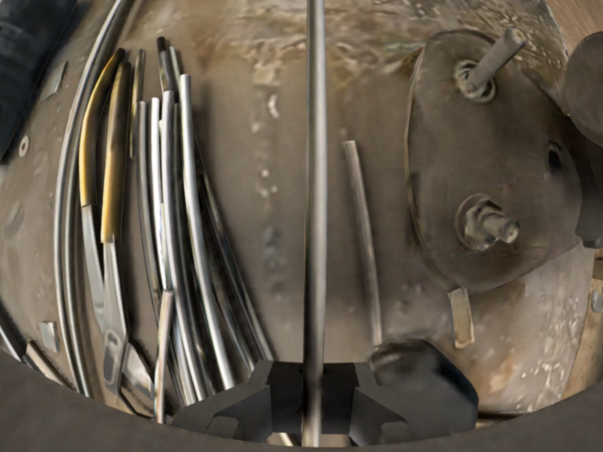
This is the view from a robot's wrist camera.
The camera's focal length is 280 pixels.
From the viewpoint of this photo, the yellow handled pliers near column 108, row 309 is 127 mm away.
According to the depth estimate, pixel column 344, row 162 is 129 mm from the camera.
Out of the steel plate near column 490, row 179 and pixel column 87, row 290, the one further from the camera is pixel column 87, row 290.
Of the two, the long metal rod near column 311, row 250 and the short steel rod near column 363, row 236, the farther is the short steel rod.
